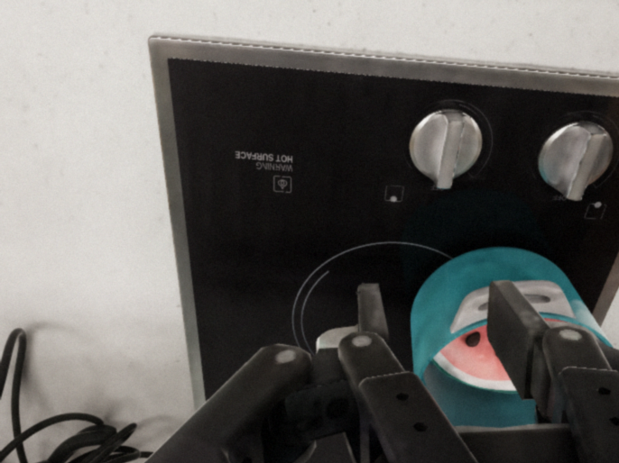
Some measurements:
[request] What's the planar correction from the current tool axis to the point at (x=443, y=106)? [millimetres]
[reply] You'd move 26 millimetres to the right and 58 millimetres up.
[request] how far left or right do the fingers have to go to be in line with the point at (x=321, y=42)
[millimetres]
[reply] Best guess: 41 millimetres to the left.
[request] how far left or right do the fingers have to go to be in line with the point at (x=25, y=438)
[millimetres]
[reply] Best guess: 257 millimetres to the left.
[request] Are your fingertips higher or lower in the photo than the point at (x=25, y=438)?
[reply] In the photo, the fingertips appear higher than the point at (x=25, y=438).
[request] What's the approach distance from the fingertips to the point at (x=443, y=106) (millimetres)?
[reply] 137 millimetres from the fingertips.
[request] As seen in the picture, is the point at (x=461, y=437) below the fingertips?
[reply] Yes.
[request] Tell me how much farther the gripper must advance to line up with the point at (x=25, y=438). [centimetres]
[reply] 14.4 centimetres forward.
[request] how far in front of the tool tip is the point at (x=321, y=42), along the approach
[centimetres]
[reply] Around 13.8 centimetres forward.
